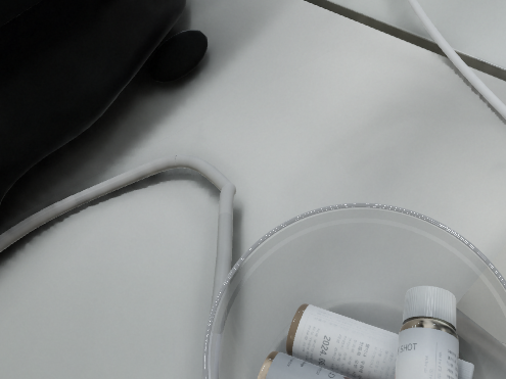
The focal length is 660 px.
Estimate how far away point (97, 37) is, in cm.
37.1
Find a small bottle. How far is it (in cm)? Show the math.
Location: (438, 340)
Edge pixels: (396, 357), (457, 359)
Size in the image = √((457 − 396)² + (359 − 357)²) = 61 px
Actual size ≈ 2.3 cm
Depth = focal length × actual size ÷ size in the image = 660 × 2.3 ÷ 61 = 24.9 cm
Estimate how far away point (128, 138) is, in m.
0.396
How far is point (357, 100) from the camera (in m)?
0.402
